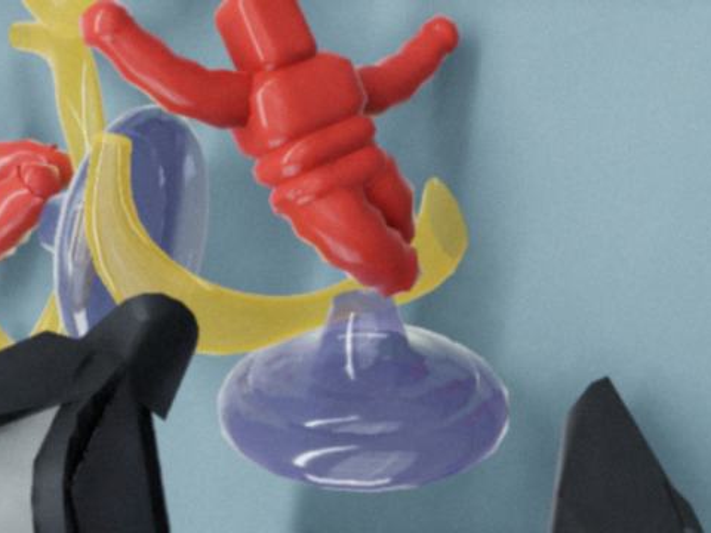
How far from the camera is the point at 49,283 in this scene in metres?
0.168

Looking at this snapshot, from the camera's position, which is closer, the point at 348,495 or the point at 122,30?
the point at 122,30

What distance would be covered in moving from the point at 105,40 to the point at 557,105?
0.062 metres

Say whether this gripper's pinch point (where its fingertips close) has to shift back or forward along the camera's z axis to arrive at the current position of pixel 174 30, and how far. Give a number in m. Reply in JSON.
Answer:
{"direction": "forward", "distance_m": 0.024}

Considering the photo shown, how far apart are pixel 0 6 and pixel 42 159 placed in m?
0.040

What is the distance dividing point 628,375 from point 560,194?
0.026 m

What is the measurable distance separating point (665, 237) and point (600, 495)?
40 mm

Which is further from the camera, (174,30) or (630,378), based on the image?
(174,30)

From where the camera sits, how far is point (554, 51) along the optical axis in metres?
0.134

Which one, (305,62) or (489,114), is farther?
(489,114)

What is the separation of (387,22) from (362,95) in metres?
0.027

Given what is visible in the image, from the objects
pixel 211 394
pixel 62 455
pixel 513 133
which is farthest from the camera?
pixel 211 394

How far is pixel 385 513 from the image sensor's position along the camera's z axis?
0.488 ft

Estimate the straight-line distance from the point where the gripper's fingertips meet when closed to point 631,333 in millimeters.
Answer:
37

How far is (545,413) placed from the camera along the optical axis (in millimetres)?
139

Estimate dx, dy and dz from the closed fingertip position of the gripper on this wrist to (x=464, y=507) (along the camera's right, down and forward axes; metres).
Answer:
(0.013, 0.014, 0.013)

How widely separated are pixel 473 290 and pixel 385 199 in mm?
26

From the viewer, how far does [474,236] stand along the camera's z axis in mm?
140

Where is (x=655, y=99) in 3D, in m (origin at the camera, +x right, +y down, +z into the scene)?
(0.040, -0.022, 0.130)

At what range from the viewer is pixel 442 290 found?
0.469 feet

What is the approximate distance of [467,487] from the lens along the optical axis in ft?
0.472

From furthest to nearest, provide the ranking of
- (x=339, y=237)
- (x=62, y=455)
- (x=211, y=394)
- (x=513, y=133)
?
(x=211, y=394)
(x=513, y=133)
(x=339, y=237)
(x=62, y=455)

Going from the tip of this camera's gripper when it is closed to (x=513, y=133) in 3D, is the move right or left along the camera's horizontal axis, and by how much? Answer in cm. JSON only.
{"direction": "right", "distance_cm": 1.9}

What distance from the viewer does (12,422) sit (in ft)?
0.290

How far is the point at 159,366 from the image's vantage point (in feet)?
0.326

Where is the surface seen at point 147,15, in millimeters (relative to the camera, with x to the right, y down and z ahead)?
(-33, -40, 157)

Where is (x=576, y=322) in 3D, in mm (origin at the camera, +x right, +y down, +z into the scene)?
(31, 8, 136)
